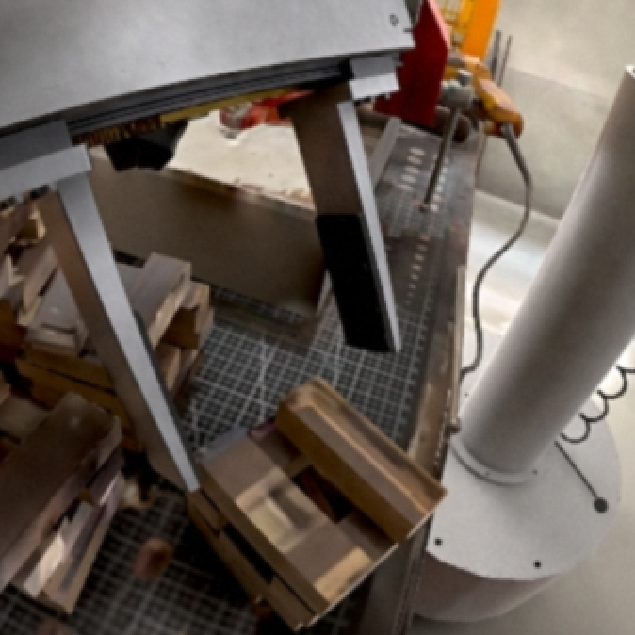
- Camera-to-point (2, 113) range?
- 9.3 cm
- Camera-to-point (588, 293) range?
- 58.4 cm
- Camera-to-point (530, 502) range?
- 79.7 cm
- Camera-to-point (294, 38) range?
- 14.2 cm
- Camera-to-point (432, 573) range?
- 74.1 cm
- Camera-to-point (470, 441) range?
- 82.6 cm
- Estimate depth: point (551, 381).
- 67.3 cm
